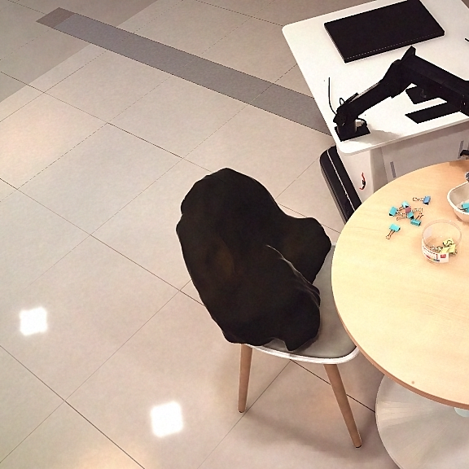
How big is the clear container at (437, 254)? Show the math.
Real size: about 11.9 cm
Edges: (441, 219), (441, 264)
Size in the image = 264 - 219 = 45 px
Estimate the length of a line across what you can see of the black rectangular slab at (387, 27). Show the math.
Real size: about 38.2 cm
Edges: (333, 43), (432, 15)
Size in the image = sqrt((432 - 333)^2 + (43 - 15)^2) = 103 px
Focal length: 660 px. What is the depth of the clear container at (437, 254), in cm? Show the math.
Depth = focal length * real size / size in the image = 660 * 11.9 / 45 = 174.5 cm
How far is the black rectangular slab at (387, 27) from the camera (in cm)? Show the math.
Depth = focal length * real size / size in the image = 660 * 38.2 / 103 = 244.8 cm
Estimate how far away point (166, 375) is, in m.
2.481
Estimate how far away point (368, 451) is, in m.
2.174
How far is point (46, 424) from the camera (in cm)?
241.0
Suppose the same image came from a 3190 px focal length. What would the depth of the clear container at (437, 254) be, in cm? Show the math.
Depth = focal length * real size / size in the image = 3190 * 11.9 / 45 = 843.6 cm
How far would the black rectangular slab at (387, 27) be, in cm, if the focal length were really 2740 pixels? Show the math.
Depth = focal length * real size / size in the image = 2740 * 38.2 / 103 = 1016.2 cm
